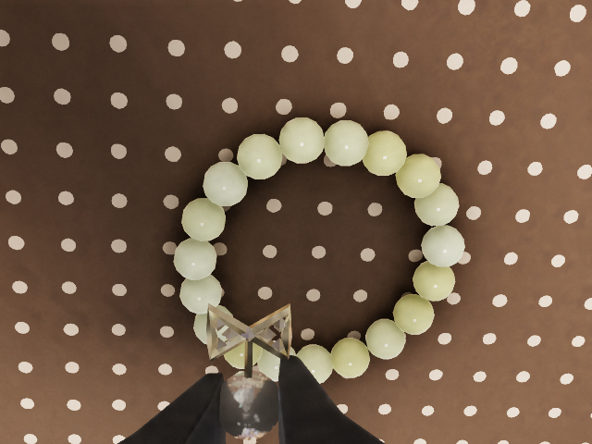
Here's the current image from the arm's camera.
<question>farther from camera: the pearl drop earring at column 242, row 418 or the light green bead bracelet at column 220, row 178? Tell me briefly.</question>
<answer>I'd go with the light green bead bracelet.</answer>
<question>farther from camera: the surface at column 395, row 346 or the surface at column 252, row 432? Tell me briefly.</question>
<answer>I'd go with the surface at column 395, row 346.</answer>
<question>farther from camera: the surface at column 427, row 168 or the surface at column 240, row 430? Tell me briefly.</question>
<answer>I'd go with the surface at column 427, row 168.</answer>
